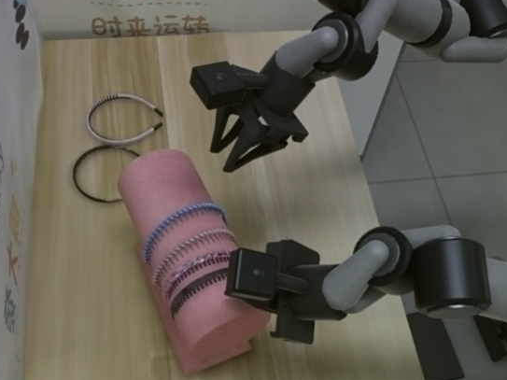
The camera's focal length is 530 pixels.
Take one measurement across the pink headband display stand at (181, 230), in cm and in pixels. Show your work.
Physical size ≈ 32.7 cm
Edges: (150, 152), (232, 357)
Apparent size = sqrt((232 - 150)^2 + (357 - 152)^2) = 221 px
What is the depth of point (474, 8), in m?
0.683
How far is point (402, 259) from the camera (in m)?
0.475
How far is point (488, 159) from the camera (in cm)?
201.5
